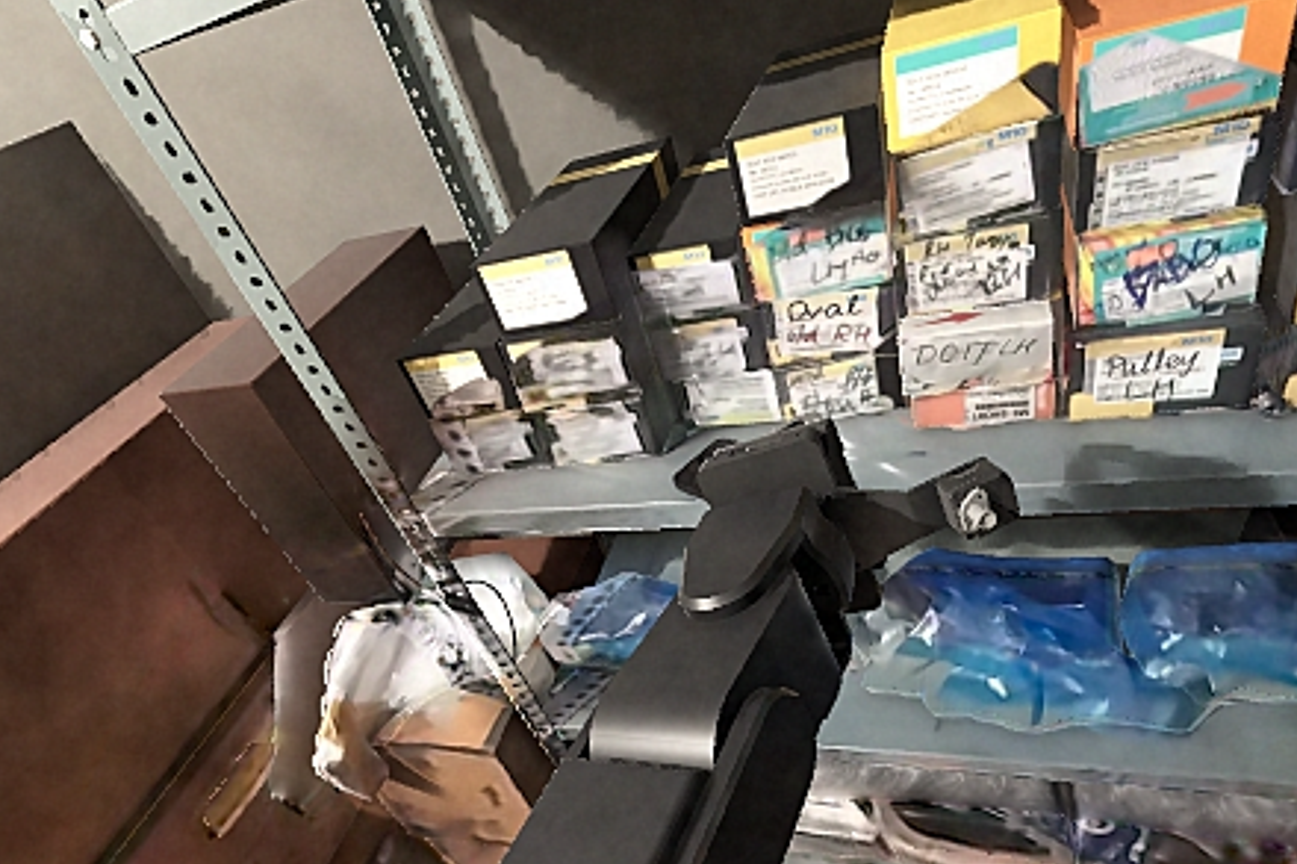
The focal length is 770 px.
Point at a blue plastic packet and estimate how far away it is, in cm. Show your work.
Location: (1221, 603)
Opposite edges: (1255, 542), (1262, 701)
Apparent size = sqrt((1262 - 1255)^2 + (701 - 542)^2) = 159 px
Actual size ≈ 15.8 cm
Depth = focal length * actual size / apparent size = 770 * 15.8 / 159 = 76.5 cm
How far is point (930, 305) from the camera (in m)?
0.610
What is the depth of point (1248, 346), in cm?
53.5
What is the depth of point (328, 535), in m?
0.852
